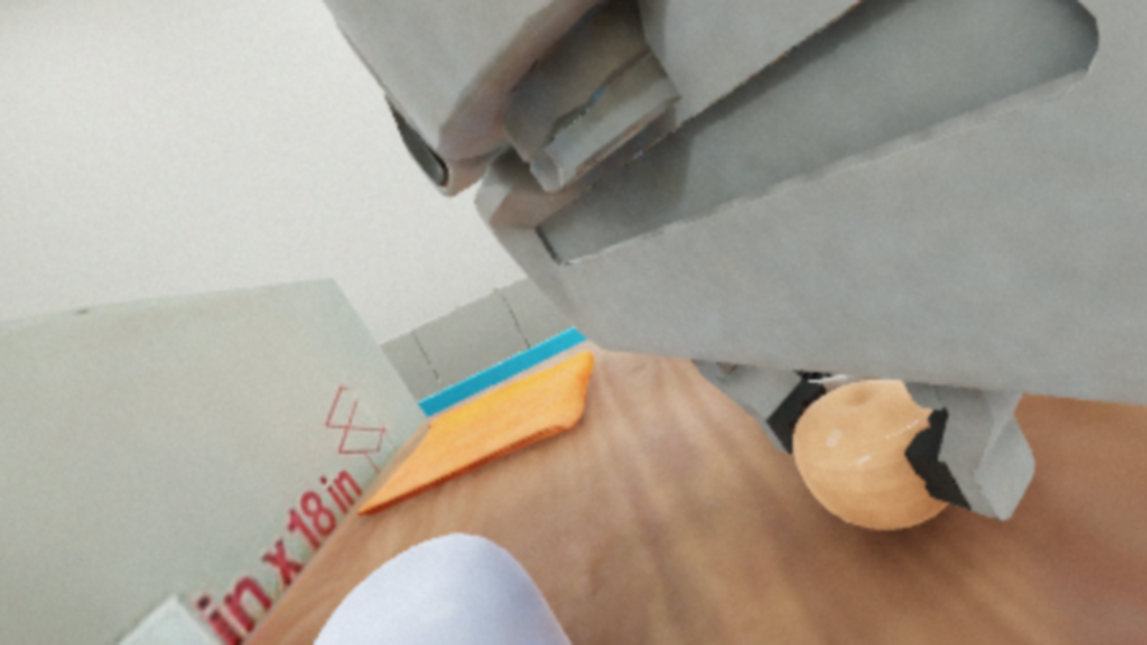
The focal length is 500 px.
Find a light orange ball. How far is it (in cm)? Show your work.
Pixel: (890, 495)
Endpoints: (854, 382), (879, 530)
Span in the image = √((879 - 854)² + (530 - 382)²) = 150 px
True span ≈ 3.6 cm
Distance = focal length · true span / span in the image = 500 · 3.6 / 150 = 12.0 cm
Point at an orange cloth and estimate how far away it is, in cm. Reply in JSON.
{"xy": [477, 434], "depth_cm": 34.4}
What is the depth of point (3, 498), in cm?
17.5
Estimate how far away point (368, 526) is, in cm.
29.7
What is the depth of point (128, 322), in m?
0.26
